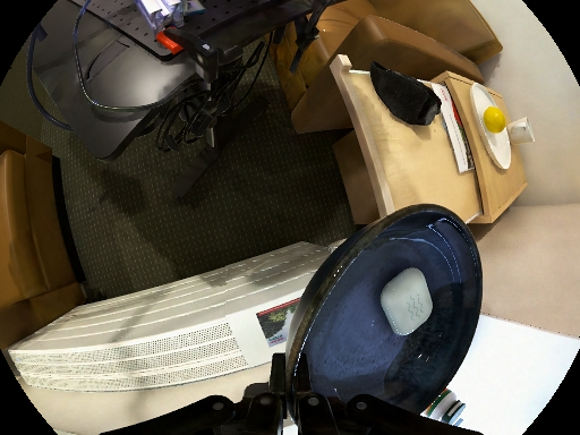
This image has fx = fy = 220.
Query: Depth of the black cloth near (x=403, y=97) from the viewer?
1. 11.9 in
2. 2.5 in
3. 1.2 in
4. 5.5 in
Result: 1
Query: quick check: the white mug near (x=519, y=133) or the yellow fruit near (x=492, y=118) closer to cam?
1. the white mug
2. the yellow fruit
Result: 2
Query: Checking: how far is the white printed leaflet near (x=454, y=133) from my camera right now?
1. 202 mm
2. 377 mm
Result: 2
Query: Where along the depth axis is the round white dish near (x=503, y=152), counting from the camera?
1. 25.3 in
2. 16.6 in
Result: 2
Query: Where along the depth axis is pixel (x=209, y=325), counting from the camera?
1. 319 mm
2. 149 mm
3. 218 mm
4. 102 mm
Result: 1
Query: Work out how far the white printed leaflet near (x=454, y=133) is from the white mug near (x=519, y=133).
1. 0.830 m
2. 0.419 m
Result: 2
